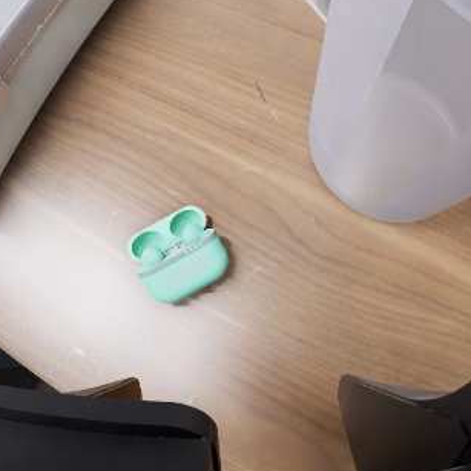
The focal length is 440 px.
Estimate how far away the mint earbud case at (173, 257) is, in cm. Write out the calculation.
Physical size ≈ 5.9 cm
Endpoints: (139, 277), (217, 233)
Size in pixels = √((217 - 139)² + (277 - 233)²) = 90 px
Distance = focal length × physical size / size in pixels = 440 × 5.9 / 90 = 28.8 cm
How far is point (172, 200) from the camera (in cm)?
32.6
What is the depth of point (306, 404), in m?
0.277
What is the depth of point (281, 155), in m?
0.337
